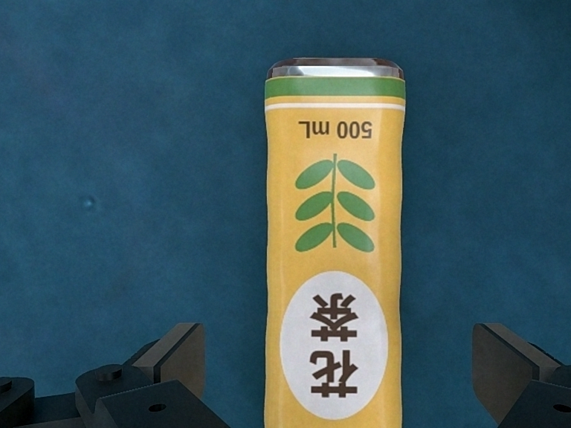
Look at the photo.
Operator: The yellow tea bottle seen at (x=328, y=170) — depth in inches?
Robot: 6.7
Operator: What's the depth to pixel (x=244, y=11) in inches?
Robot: 8.8
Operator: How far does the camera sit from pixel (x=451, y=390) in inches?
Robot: 9.0
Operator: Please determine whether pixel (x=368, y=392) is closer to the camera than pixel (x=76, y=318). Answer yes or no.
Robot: Yes
